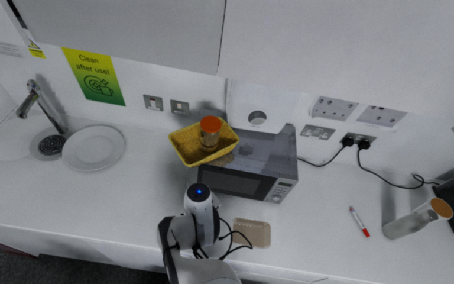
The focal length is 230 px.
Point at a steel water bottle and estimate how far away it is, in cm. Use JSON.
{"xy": [411, 227], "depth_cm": 94.3}
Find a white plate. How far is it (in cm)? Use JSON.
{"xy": [86, 142], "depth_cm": 114.4}
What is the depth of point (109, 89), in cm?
105.3
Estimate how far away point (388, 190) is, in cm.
122.5
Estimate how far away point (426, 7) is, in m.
0.410
